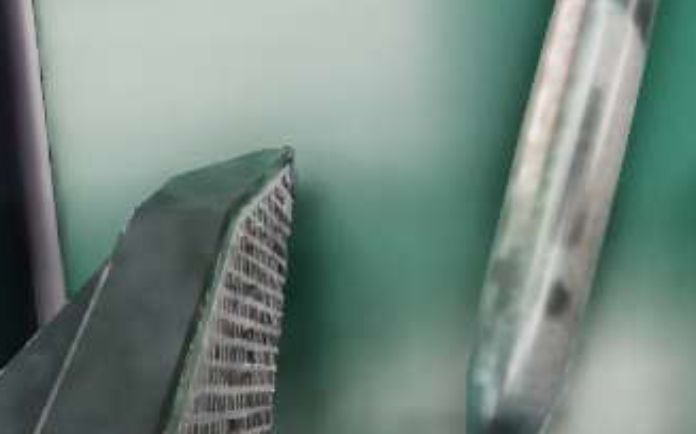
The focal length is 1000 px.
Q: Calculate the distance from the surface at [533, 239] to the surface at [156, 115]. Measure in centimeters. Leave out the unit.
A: 4.4
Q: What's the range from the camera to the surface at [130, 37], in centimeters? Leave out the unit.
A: 11.4
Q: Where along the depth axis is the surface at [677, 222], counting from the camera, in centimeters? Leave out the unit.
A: 10.8
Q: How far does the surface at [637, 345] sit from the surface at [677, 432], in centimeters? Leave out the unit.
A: 1.0
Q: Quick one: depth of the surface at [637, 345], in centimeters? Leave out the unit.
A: 10.7
